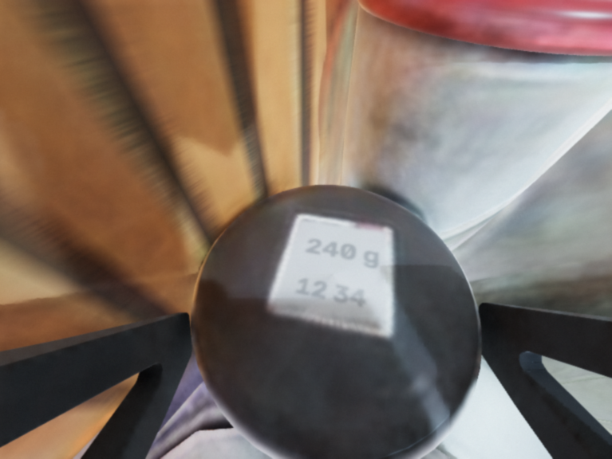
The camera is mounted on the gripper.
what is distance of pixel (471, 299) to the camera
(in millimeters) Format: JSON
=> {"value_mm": 65}
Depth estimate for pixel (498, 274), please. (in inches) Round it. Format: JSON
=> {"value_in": 3}
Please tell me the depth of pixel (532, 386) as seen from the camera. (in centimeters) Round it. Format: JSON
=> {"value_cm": 5}
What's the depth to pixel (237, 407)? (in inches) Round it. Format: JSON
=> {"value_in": 2}
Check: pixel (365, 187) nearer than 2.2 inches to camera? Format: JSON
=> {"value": false}
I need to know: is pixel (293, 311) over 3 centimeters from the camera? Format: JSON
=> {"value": true}
